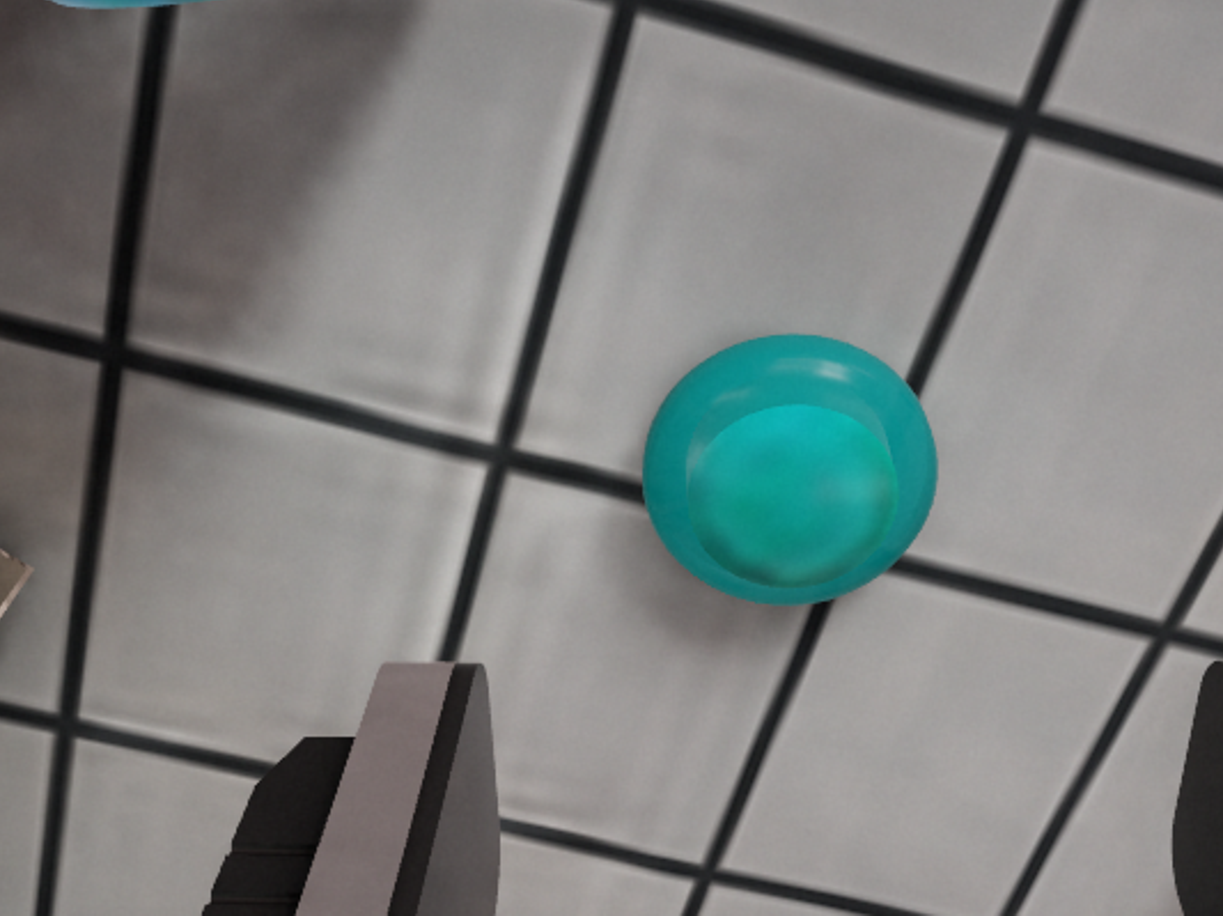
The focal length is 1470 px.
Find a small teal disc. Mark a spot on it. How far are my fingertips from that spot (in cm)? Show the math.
Where the fingertips would meet: pixel (844, 791), depth ≈ 10.5 cm
Small teal disc: pixel (811, 421), depth ≈ 13.7 cm
Forward = object depth − fingertip depth = 13.7 − 10.5 = 3.2 cm
Right of the fingertips ≈ 0.0 cm
Down from the fingertips ≈ -2.7 cm
Distance = √(forward² + right² + down²) = √(3.2² + 0.0² + (-2.7)²) = 4.2 cm
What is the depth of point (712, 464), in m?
0.14
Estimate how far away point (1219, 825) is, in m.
0.10
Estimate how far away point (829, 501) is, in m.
0.14
